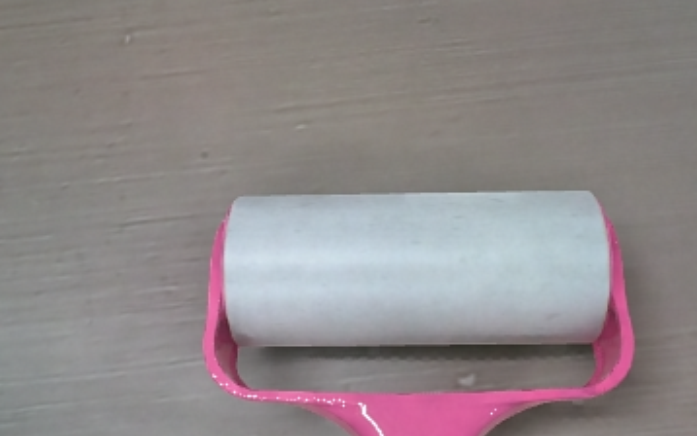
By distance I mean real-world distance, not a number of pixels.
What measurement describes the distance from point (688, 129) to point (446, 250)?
109mm

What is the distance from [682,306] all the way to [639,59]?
87 mm

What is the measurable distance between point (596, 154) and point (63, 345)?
182mm

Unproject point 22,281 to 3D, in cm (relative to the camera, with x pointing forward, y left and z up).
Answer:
(22.5, 10.5, -2.0)

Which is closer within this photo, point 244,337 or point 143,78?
point 244,337

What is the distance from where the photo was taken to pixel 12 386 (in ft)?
0.703

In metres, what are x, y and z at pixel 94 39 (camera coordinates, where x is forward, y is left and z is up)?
(0.252, 0.091, 0.064)

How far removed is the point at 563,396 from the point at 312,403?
0.198 feet

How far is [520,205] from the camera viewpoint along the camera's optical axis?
7.12 inches

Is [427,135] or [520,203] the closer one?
[520,203]

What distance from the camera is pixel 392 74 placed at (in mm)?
240

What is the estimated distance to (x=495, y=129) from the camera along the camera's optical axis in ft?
0.756

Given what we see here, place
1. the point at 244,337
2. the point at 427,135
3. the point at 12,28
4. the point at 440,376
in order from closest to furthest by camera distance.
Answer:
the point at 244,337 < the point at 440,376 < the point at 427,135 < the point at 12,28

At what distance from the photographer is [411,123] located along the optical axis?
233 mm

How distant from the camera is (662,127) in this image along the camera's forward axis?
0.743 ft

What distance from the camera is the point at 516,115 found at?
232mm

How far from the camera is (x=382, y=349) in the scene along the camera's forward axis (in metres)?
0.210

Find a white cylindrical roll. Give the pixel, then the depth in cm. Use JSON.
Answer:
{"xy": [421, 271], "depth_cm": 17.4}
